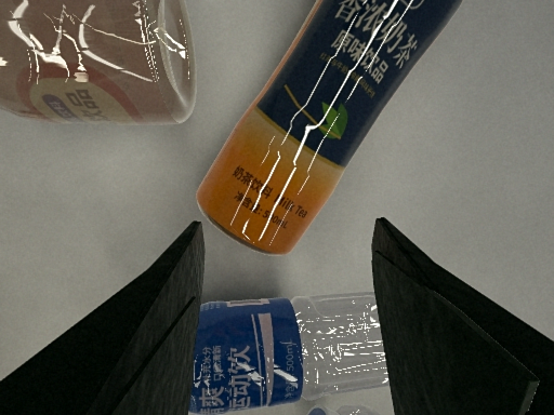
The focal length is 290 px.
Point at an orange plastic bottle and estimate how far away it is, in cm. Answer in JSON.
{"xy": [392, 37], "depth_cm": 12.5}
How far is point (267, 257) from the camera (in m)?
0.216
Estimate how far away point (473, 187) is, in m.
0.234
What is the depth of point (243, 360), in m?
0.164
